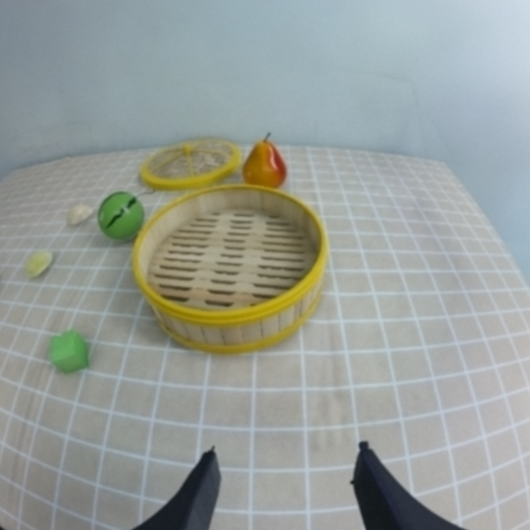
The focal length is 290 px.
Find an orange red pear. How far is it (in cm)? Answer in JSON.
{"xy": [265, 167], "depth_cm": 44.7}
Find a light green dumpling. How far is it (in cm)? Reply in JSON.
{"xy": [42, 263], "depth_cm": 34.8}
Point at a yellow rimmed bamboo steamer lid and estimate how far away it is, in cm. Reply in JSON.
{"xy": [203, 154], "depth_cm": 54.6}
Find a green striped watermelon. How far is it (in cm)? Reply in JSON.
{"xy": [111, 222], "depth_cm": 35.2}
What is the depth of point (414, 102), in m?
0.546
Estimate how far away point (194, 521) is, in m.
0.067
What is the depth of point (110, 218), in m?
0.350
